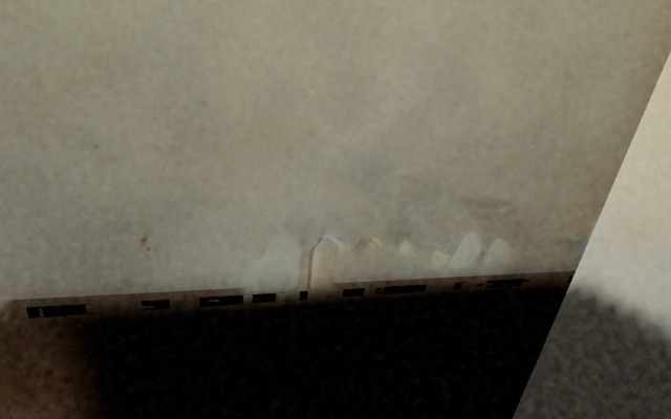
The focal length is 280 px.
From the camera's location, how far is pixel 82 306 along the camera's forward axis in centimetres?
51.5

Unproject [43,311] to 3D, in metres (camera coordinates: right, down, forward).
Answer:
(-0.520, 0.182, 0.501)

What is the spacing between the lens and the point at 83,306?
0.516 m

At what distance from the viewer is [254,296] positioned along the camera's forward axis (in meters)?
0.598

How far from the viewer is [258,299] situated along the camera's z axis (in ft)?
1.977

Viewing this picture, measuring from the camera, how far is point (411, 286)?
0.700 meters

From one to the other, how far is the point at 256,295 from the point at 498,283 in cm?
64.3

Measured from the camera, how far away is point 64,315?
513mm

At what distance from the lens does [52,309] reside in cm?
50.4

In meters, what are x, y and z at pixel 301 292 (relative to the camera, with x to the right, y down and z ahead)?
(-0.076, 0.185, 0.625)

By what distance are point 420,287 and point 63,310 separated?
2.413 ft

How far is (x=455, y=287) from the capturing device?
740 mm

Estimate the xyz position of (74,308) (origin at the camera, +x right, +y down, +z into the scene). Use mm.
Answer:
(-475, 181, 513)

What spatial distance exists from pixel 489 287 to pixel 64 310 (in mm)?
950

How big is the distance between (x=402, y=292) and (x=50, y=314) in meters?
0.704

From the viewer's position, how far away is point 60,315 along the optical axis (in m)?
0.511
